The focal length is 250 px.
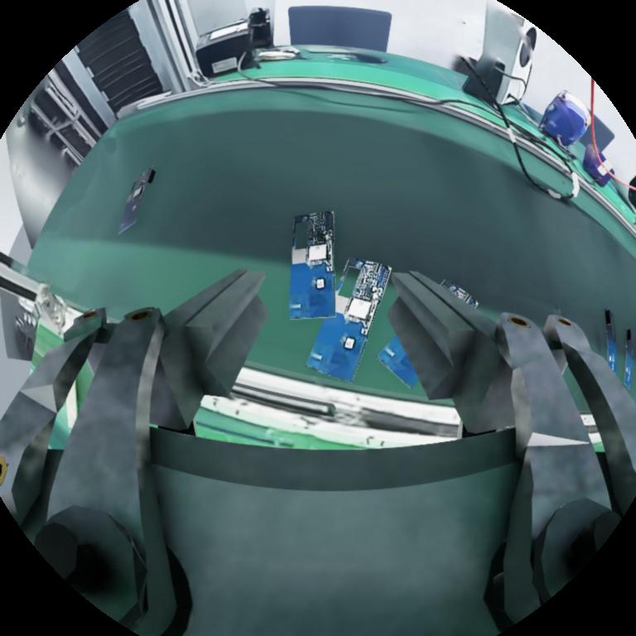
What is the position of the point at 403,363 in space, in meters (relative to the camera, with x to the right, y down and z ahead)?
(0.065, 0.034, 0.180)

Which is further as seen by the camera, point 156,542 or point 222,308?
point 222,308

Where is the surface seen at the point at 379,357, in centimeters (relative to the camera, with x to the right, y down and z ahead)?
(4.7, 3.0, 18.6)

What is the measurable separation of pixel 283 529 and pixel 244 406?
0.177 metres

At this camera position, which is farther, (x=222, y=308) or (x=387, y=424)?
(x=387, y=424)

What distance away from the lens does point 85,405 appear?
0.065 feet

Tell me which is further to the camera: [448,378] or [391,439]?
[391,439]

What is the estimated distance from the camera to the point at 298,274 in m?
0.202

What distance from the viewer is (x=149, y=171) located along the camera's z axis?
23.8 centimetres

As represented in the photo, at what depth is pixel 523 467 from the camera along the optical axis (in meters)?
0.016

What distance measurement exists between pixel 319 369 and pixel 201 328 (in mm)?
136

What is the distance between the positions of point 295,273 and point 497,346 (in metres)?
0.175

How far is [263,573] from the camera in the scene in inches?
0.46

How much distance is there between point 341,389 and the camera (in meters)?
0.180

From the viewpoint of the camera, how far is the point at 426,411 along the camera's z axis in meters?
0.174

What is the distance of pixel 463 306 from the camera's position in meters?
0.064

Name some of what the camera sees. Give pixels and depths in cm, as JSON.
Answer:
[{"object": "blue circuit board", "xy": [313, 286], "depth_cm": 19.6}]
